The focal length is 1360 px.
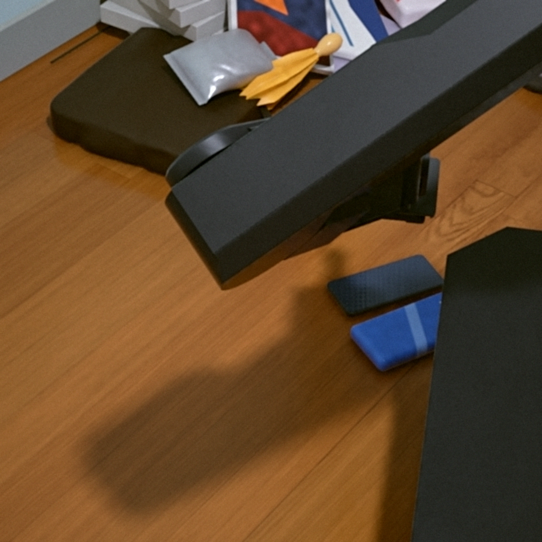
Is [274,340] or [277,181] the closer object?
[277,181]

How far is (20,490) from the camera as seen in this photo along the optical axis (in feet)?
5.03

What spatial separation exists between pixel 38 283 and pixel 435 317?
1.720 feet

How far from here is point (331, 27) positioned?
7.333 feet

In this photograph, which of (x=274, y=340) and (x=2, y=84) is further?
(x=2, y=84)

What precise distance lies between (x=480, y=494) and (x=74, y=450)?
1.803 feet

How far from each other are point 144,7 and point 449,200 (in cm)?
61.1

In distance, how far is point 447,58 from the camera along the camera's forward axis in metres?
1.05

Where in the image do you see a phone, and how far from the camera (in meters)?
(358, 287), 1.785 meters

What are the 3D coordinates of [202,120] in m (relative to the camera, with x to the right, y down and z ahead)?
(-0.101, -0.222, 2.000)

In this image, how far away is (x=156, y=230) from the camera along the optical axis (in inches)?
74.20

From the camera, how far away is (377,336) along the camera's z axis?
169.7 cm

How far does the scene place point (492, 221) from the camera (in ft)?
6.25

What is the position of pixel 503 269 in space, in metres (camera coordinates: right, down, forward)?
(0.250, -0.002, 1.456)

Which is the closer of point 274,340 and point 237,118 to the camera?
point 274,340

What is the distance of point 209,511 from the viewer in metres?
1.51

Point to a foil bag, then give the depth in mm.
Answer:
(212, 74), 2021 mm

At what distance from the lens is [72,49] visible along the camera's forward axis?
223.0 centimetres

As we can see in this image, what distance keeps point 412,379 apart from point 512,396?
36.3cm
